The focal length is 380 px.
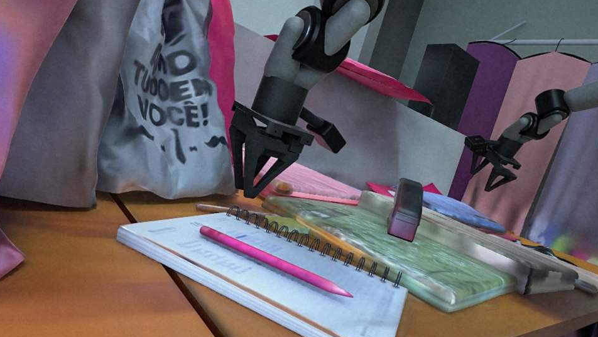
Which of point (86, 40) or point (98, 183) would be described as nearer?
point (86, 40)

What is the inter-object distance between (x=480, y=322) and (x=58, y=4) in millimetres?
403

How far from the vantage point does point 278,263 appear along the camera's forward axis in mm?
291

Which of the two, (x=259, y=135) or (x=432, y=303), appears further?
(x=259, y=135)

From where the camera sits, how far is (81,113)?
300mm

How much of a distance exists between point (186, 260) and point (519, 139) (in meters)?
0.944

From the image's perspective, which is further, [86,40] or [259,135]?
[259,135]

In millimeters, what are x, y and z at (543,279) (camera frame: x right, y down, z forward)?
(364, 165, 556)

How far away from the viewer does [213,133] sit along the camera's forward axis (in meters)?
0.508

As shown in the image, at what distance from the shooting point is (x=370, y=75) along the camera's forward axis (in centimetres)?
95.5

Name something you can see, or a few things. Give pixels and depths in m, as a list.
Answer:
- large pink bag (368, 70): 0.907 m
- black stapler (404, 202): 0.527 m

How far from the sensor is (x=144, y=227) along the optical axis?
0.978ft

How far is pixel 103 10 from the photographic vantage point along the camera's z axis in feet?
0.979

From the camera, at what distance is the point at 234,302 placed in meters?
0.249

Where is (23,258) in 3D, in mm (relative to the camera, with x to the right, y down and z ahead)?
(-156, 51, 216)

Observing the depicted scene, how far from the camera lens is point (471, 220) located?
3.478 ft

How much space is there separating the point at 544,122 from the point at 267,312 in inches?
34.94

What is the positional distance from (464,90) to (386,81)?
25.56 inches
